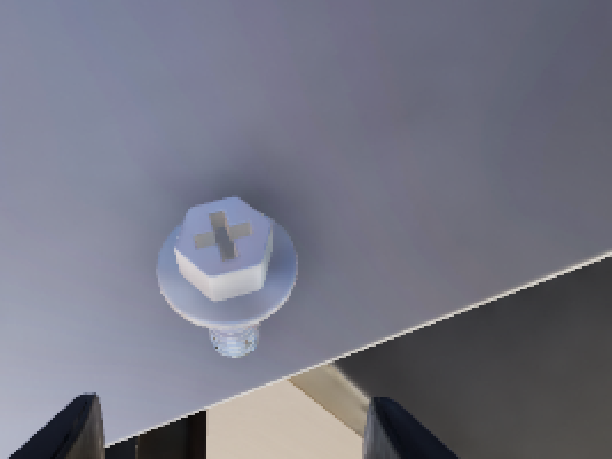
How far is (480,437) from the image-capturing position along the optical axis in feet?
1.702

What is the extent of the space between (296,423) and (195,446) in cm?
129.0

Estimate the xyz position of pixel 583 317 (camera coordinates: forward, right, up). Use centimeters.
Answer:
(42.1, 18.0, -6.0)

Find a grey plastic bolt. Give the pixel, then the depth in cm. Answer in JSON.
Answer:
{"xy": [232, 265], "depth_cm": 12.3}

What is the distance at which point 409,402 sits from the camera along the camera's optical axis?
475 millimetres

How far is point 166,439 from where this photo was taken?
307mm

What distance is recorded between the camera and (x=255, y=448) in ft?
5.265

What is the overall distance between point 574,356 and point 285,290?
380mm

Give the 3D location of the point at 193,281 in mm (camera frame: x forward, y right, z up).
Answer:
(129, -26, -12)

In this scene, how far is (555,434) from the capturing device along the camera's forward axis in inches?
20.64

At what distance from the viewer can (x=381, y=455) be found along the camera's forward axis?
0.281ft

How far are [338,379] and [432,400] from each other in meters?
0.090

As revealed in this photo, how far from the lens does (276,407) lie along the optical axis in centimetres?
147.5

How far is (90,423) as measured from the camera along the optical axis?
8.3 cm

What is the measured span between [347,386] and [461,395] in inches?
4.24
